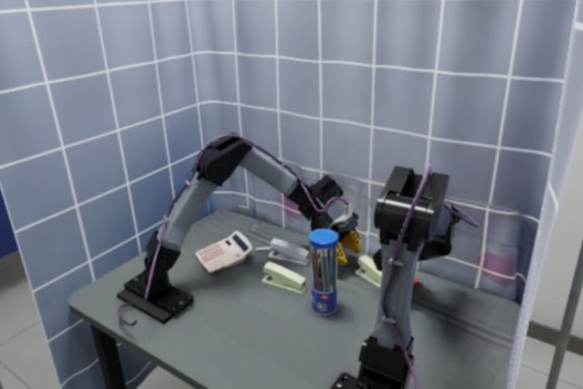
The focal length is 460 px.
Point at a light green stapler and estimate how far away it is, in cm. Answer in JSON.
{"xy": [274, 273], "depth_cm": 119.0}
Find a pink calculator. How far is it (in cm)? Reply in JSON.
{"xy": [237, 246], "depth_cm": 134.1}
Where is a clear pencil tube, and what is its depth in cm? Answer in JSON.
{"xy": [328, 301], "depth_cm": 107.7}
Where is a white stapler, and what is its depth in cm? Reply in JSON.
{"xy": [293, 253], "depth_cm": 129.0}
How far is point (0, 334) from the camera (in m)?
2.12
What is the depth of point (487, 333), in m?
1.03
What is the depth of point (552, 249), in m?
1.84
